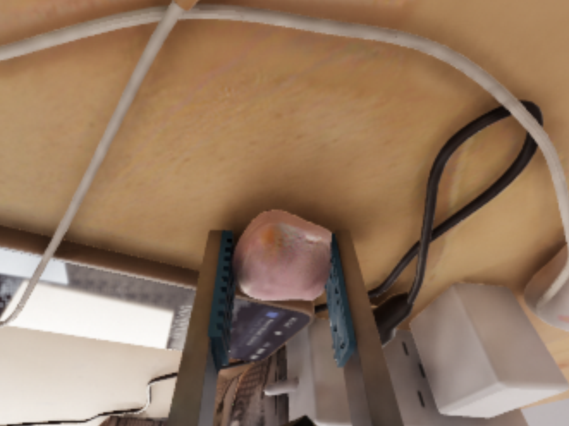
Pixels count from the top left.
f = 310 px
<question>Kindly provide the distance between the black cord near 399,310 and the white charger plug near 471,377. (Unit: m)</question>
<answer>0.038</answer>
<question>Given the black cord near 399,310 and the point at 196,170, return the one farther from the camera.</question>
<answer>black cord near 399,310</answer>
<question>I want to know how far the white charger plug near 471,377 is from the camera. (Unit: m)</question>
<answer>0.143</answer>
